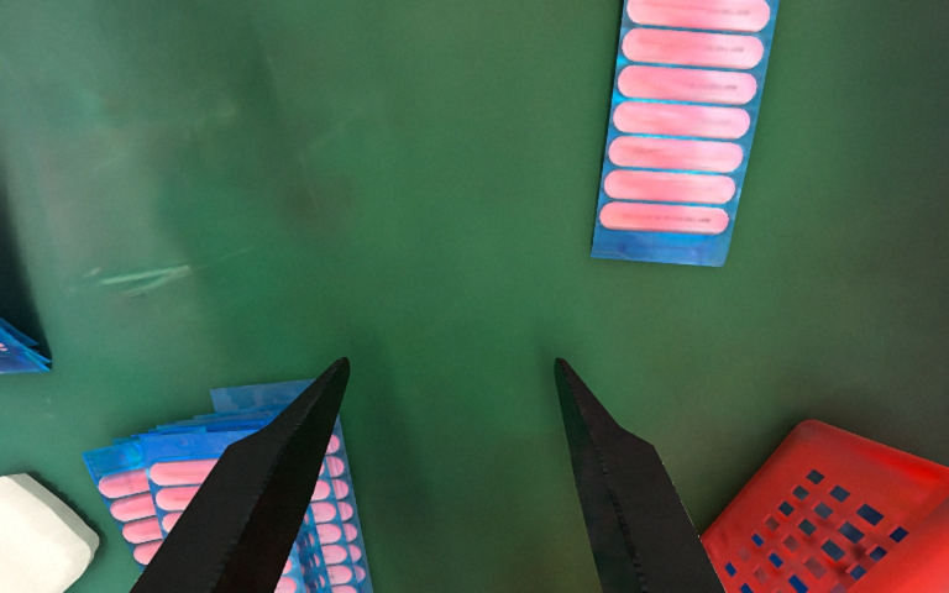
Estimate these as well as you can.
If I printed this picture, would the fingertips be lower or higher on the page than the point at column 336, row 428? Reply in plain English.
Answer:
In the picture, the fingertips appear higher than the point at column 336, row 428.
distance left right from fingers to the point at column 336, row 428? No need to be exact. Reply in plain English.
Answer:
5 cm left, approximately.
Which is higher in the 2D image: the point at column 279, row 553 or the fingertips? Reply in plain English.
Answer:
In the 2D image, the fingertips appear higher than the point at column 279, row 553.
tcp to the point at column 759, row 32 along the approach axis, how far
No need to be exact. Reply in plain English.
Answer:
That'd be 7 cm.
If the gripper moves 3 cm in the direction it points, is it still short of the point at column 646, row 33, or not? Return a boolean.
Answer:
true
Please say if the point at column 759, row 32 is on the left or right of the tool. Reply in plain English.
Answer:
I'd say right.
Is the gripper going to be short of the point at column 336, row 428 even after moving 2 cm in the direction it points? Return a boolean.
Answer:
false
